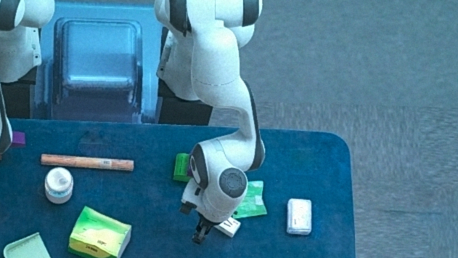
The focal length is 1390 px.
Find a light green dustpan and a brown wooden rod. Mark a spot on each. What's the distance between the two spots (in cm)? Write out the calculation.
Light green dustpan: at (29, 253), depth: about 356.6 cm
Brown wooden rod: at (113, 163), depth: about 365.5 cm
Gap in the image plane: about 31.4 cm
Depth gap = 365.5 - 356.6 = 8.9 cm
Total distance = sqrt(gap in the image plane^2 + depth gap^2) = sqrt(31.4^2 + 8.9^2) = 32.6 cm
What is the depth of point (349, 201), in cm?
371.8
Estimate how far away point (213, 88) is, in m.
3.133
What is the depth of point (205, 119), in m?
3.868
